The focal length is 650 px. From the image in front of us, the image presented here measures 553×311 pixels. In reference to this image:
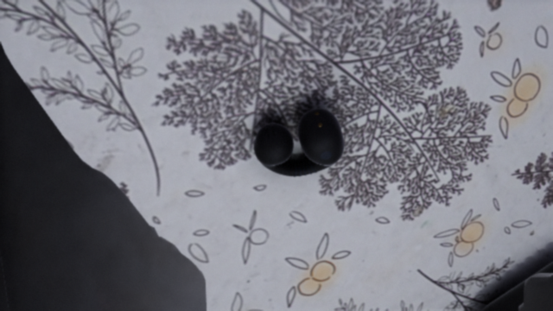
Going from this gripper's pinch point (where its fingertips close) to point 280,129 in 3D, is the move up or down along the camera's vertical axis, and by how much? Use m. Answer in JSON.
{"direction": "up", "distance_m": 0.023}

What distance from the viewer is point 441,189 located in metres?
0.236

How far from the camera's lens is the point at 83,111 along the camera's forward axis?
0.182 m

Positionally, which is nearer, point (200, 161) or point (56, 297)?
point (56, 297)

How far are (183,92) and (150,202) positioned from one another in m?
0.038

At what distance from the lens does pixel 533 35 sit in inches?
8.47

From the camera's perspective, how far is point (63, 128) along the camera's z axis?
183mm

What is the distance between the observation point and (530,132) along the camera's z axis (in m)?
0.236

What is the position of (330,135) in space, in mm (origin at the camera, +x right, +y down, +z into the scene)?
(16, -6, 191)

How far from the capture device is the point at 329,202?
22.4cm

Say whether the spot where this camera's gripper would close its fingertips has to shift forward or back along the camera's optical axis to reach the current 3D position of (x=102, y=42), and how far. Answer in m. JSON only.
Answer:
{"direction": "forward", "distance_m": 0.083}

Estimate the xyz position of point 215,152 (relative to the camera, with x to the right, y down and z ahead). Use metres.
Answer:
(-0.019, -0.001, 0.201)

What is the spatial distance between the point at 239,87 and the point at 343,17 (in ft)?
0.121

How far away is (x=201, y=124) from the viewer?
195 millimetres

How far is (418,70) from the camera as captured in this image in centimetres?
20.9

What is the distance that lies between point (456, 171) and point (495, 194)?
2.3 cm

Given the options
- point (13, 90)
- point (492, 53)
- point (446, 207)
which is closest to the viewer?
point (13, 90)

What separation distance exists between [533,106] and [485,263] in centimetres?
6.9

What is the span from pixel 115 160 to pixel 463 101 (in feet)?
0.379

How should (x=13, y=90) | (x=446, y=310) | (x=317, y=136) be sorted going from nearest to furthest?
1. (x=13, y=90)
2. (x=317, y=136)
3. (x=446, y=310)

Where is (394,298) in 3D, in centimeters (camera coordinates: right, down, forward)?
(4.6, 5.6, 25.6)

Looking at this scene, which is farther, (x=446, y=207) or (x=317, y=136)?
(x=446, y=207)

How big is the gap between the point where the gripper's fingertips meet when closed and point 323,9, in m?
0.113

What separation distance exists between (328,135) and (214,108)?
0.114 feet

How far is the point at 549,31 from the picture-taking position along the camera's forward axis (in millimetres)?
216

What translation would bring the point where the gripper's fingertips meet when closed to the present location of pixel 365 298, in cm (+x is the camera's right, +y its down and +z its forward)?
(2.2, 4.0, 16.0)

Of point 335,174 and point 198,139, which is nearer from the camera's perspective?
point 198,139
